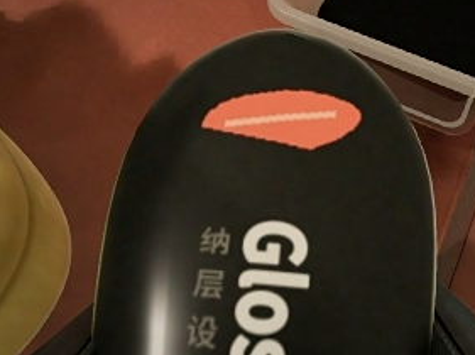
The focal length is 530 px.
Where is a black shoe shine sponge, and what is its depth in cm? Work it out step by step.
Location: (294, 173)
Edge pixels: (94, 295), (434, 315)
Size in pixels = √((434 − 94)² + (315 − 295)²) = 341 px
True size ≈ 4.7 cm
Depth = focal length × true size / size in pixels = 530 × 4.7 / 341 = 7.3 cm
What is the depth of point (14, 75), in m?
0.294
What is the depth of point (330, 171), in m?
0.079
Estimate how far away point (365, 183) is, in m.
0.079
